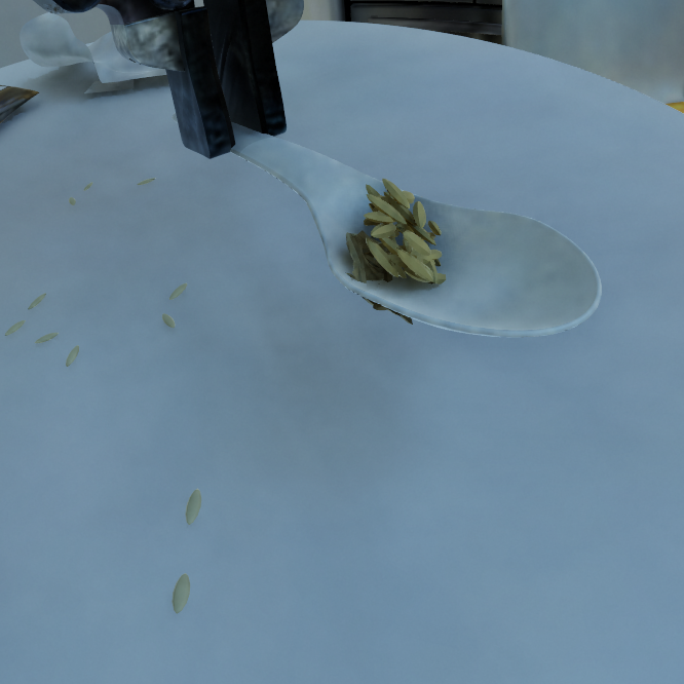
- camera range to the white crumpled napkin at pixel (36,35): 331mm
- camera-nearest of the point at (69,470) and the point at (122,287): the point at (69,470)
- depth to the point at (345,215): 113mm
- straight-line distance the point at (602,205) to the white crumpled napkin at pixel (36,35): 354mm
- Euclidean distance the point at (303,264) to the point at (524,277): 91mm
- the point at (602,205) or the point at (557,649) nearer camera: the point at (557,649)
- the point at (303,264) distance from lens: 175mm
